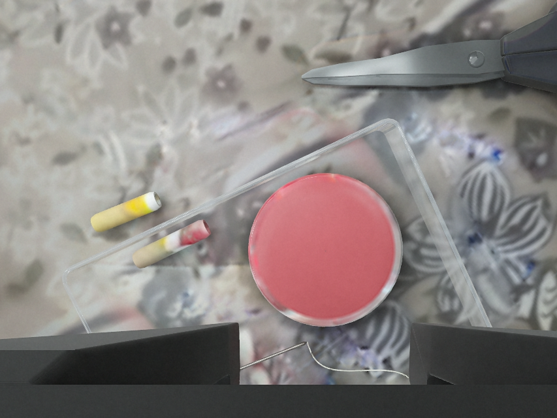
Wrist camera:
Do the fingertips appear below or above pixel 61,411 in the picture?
above
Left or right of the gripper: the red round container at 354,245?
right
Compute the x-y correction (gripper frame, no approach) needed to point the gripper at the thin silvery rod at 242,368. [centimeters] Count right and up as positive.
-2.4, -2.3
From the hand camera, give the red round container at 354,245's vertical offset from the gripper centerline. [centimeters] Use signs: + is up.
1.7
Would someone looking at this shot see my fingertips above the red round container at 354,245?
no
